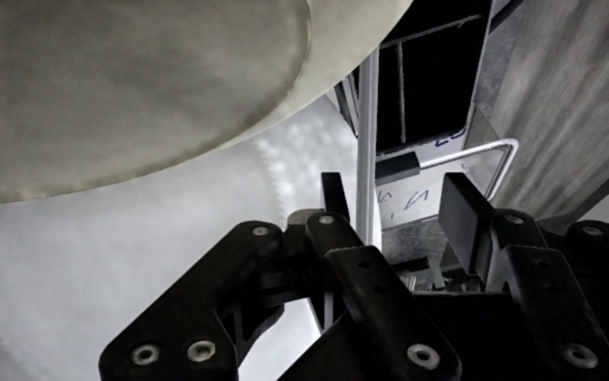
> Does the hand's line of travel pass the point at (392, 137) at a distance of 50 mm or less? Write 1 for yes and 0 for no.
1
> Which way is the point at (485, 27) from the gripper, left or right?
right
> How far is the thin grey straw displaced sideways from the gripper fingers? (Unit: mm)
left: 5
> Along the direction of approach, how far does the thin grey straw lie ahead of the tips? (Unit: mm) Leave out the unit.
20
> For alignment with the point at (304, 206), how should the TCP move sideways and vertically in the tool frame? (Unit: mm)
left: 33; down: 18
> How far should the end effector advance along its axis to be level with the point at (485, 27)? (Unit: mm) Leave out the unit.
36
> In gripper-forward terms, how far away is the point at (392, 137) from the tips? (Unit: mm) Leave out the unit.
103
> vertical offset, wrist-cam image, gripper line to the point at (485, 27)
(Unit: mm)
up: 58
